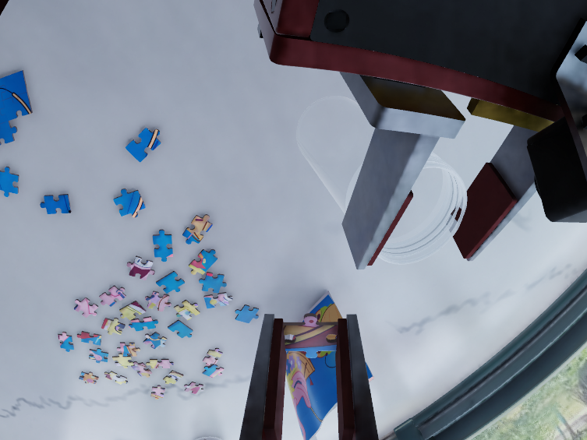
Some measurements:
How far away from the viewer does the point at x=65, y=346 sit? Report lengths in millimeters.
293 mm
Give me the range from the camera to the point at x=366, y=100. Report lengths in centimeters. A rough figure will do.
8 cm
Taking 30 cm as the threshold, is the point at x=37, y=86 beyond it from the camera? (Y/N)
N
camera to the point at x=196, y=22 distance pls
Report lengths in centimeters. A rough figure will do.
19 cm
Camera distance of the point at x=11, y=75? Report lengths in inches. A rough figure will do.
7 in
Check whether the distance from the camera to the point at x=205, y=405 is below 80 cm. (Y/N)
Y
